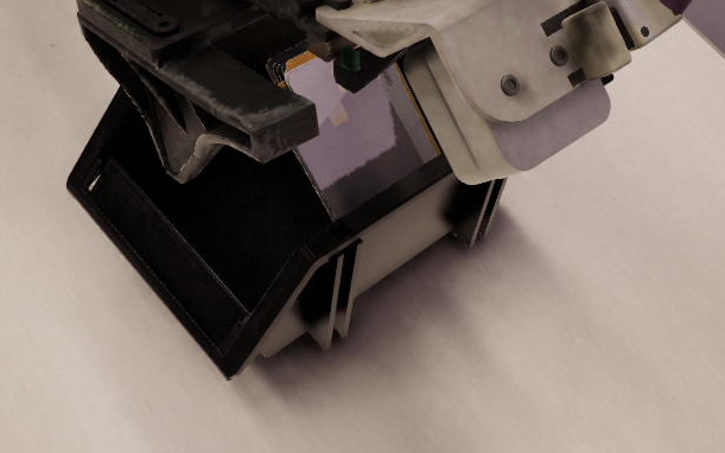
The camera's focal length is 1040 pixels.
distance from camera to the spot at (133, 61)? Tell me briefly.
338mm.
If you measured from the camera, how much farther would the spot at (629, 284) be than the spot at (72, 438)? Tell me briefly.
The spot at (629, 284) is farther by 71mm.
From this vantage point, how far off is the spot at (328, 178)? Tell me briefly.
It's roughly 470mm from the lens.
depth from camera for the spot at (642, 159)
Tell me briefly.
That's 538mm.
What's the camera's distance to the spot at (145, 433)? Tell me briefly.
426mm.
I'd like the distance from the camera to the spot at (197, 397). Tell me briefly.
The camera is 437mm from the spot at (197, 397).
